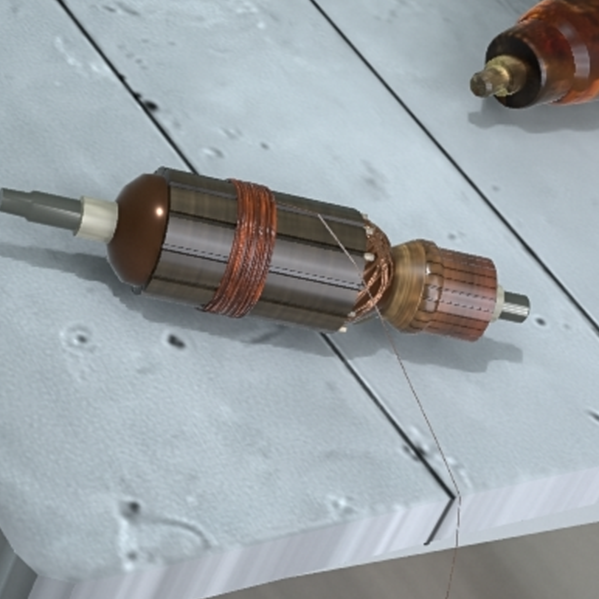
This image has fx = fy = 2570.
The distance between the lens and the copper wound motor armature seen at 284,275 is 64.3cm.
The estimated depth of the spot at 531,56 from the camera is 77.0cm.
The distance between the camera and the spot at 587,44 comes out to 77.8cm.
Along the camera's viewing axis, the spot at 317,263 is 64.5cm out.
